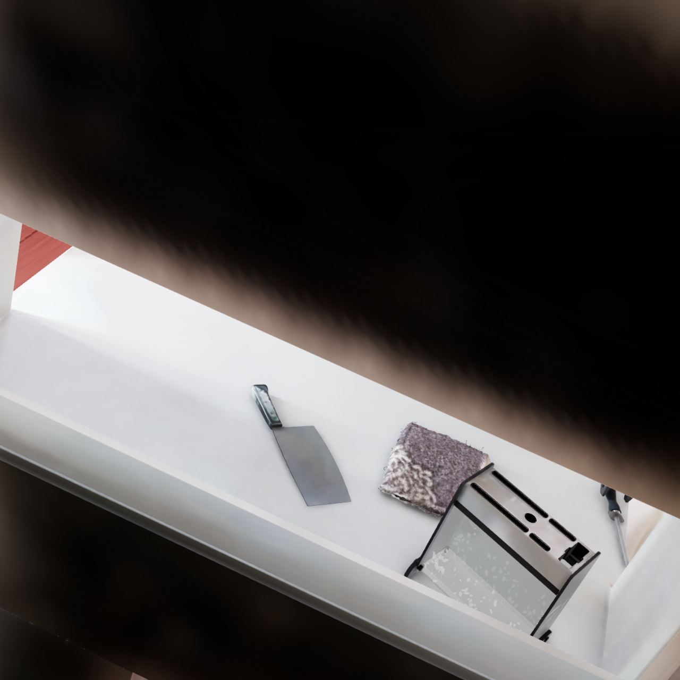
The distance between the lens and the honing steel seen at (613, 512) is one hundred seventy-five centimetres.
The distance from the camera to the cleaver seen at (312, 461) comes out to one hundred sixty-three centimetres.
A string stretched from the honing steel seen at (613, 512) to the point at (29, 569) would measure one hundred three centimetres.
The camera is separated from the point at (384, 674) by one hundred forty-seven centimetres.
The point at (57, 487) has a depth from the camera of one hundred forty-eight centimetres.
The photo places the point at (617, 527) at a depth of one hundred seventy-three centimetres.
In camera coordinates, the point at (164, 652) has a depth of one hundred sixty centimetres.
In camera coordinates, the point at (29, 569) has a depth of one hundred sixty centimetres.
